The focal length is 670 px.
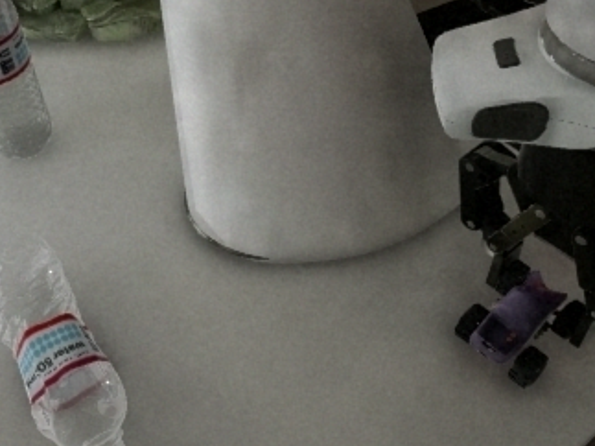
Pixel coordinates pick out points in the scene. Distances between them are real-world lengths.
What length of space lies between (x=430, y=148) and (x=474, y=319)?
0.120 meters

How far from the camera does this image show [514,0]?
5.348 ft

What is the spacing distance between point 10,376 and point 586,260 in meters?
0.377

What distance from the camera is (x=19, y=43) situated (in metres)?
0.502

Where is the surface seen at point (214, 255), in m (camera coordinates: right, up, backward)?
(-0.069, -0.025, -0.537)

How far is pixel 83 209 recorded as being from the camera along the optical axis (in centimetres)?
55.8

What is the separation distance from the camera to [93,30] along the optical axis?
0.693 metres

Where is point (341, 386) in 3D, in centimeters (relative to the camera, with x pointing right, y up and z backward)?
(2.5, -10.8, -48.1)

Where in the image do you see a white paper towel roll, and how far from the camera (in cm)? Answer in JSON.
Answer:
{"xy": [306, 63], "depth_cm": 38.1}

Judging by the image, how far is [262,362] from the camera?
0.487 m

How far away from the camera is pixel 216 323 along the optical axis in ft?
1.646

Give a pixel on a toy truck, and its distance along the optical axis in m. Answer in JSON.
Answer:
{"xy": [513, 319], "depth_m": 0.458}

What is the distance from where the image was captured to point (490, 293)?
531 mm

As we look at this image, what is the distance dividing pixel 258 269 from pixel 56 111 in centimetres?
27.3

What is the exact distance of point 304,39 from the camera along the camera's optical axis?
0.368 m
